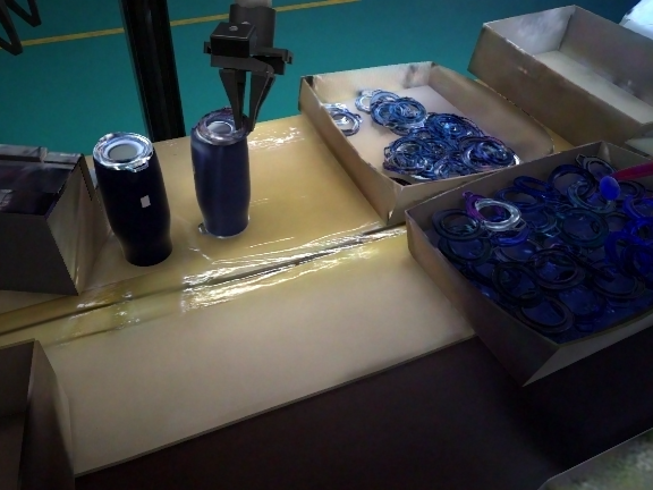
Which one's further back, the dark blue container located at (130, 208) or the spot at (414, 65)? the spot at (414, 65)
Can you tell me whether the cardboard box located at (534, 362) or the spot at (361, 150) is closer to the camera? The cardboard box located at (534, 362) is in front.
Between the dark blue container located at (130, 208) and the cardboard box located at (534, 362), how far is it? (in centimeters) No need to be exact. approx 52 centimeters
